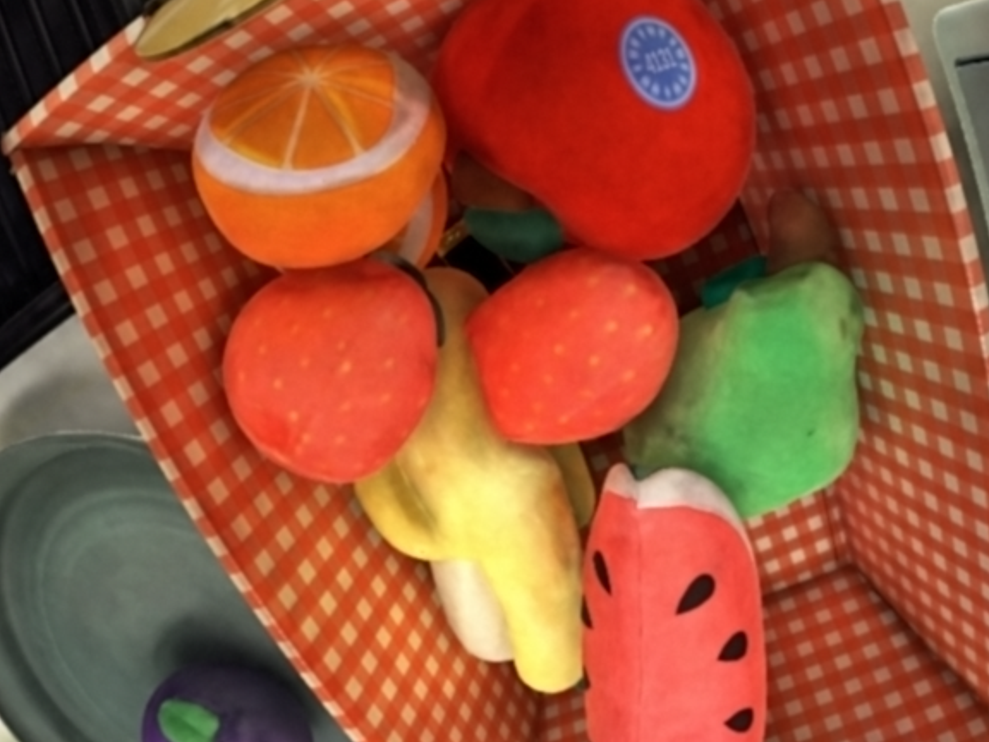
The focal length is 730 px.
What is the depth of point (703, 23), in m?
0.140
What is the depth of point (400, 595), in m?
0.211
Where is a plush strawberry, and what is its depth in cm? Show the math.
Position in the image: (555, 344)
Edges: (477, 373), (676, 315)
Size in the image = sqrt((676 - 477)^2 + (373 - 315)^2) = 207 px
Actual size: about 5.0 cm
Distance = focal length * actual size / size in the image = 730 * 5.0 / 207 = 17.6 cm
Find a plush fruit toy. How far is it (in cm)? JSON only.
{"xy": [596, 52], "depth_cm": 13.1}
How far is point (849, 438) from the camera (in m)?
0.184
